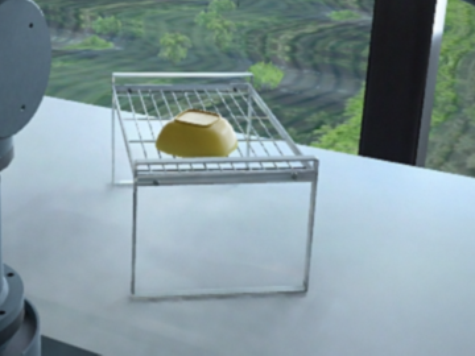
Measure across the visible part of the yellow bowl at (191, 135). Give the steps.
Real size: about 9.1 cm
Edge pixels: (159, 133), (234, 133)
Size in the image = 234 - 159 = 75 px
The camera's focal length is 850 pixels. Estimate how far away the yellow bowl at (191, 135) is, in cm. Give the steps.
Distance = focal length * real size / size in the image = 850 * 9.1 / 75 = 103.1 cm
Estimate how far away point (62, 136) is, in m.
1.493
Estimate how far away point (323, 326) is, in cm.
94.7
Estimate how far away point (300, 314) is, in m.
0.969
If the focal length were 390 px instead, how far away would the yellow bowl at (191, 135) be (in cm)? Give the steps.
Distance = focal length * real size / size in the image = 390 * 9.1 / 75 = 47.3 cm
